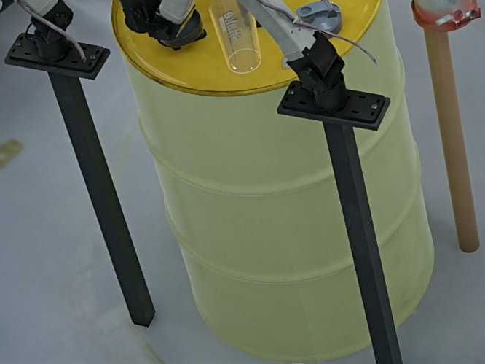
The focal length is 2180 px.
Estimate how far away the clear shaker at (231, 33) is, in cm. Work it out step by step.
Physical size ≈ 7.9 cm
Edge pixels: (218, 38), (256, 25)
Size in pixels = √((256 − 218)² + (38 − 25)²) = 40 px
Depth = focal length × physical size / size in pixels = 2180 × 7.9 / 40 = 430.6 cm
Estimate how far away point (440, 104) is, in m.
4.756
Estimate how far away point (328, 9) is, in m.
4.420
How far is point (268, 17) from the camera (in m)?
4.146
